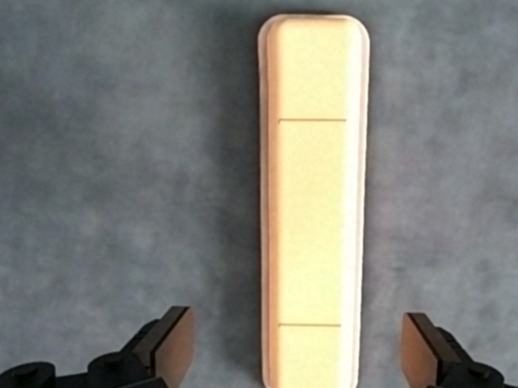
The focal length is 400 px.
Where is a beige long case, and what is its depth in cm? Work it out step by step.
Pixel: (312, 336)
Edge pixels: (260, 210), (363, 210)
Span in the image = 363 − 260 = 103 px
Physical span ≈ 5.3 cm
Distance = focal length × physical span ÷ span in the image = 400 × 5.3 ÷ 103 = 20.6 cm
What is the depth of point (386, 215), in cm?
21.1
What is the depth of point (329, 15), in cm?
19.1
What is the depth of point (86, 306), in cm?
22.3
